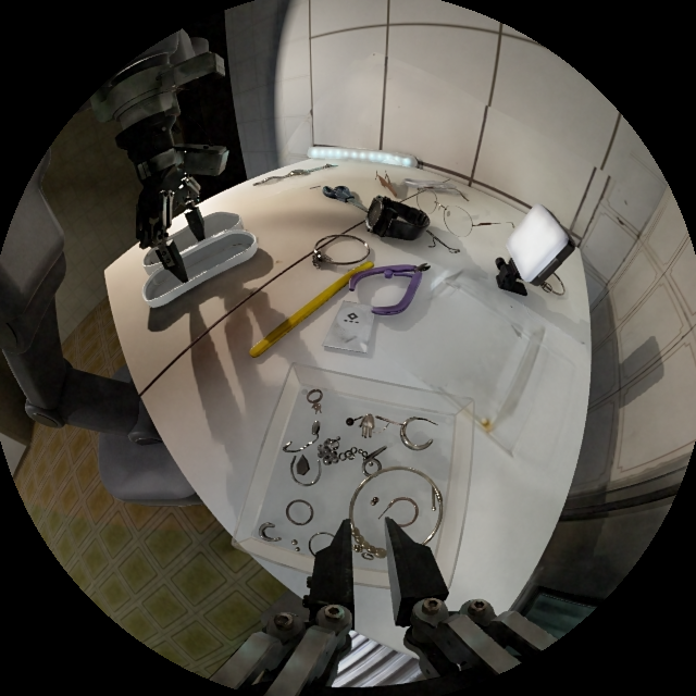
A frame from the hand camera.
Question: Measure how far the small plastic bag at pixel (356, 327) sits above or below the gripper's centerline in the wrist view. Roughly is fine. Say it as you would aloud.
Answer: Up: eleven centimetres.

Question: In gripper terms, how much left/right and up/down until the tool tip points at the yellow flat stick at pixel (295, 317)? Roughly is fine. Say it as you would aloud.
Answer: Left: six centimetres, up: twelve centimetres.

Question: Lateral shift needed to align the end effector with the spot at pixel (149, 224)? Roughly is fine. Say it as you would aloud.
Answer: Left: twenty-one centimetres.

